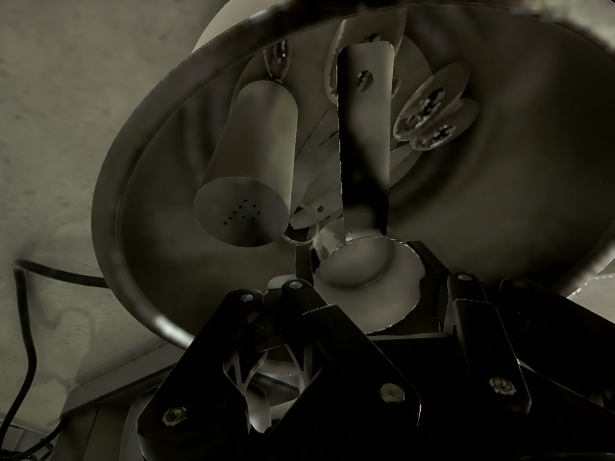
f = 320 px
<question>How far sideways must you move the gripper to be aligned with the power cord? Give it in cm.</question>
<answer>left 22.0 centimetres</answer>
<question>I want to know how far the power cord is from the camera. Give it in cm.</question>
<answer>21.9 centimetres</answer>
